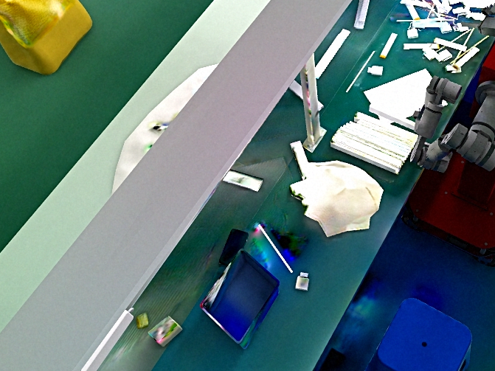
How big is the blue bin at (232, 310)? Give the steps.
Actual span ≈ 24.3 cm
Edge pixels: (221, 328), (264, 268)
Span in the image = sqrt((264 - 221)^2 + (328 - 268)^2) = 74 px
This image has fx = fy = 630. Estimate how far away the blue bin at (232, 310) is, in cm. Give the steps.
Depth = focal length * actual span / span in the image = 630 * 24.3 / 74 = 206.9 cm
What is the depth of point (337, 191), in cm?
227.6
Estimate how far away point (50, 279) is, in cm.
87.5
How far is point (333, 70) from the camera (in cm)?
260.6
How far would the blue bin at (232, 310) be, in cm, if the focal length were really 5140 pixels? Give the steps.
Depth = focal length * actual span / span in the image = 5140 * 24.3 / 74 = 1687.9 cm
